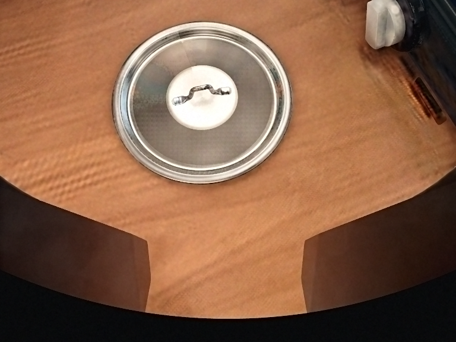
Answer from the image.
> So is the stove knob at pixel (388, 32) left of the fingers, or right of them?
Right.
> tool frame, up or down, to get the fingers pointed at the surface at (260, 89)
Down.
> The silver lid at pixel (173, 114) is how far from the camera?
Approx. 283 millimetres.
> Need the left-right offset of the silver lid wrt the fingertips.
30 millimetres left.
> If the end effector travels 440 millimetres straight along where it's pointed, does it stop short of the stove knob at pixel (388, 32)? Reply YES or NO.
NO.
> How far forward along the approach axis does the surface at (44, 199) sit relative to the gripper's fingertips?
Approx. 135 millimetres.
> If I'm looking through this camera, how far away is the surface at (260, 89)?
Approx. 290 millimetres.
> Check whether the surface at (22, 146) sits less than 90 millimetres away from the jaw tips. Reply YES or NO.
NO.
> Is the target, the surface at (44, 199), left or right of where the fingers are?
Left.
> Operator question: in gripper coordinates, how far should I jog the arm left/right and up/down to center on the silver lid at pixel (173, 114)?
30 millimetres left / 39 millimetres down.
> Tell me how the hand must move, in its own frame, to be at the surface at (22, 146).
112 millimetres left / 54 millimetres down / 158 millimetres forward.
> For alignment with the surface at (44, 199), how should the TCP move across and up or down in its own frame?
96 millimetres left / 73 millimetres down.
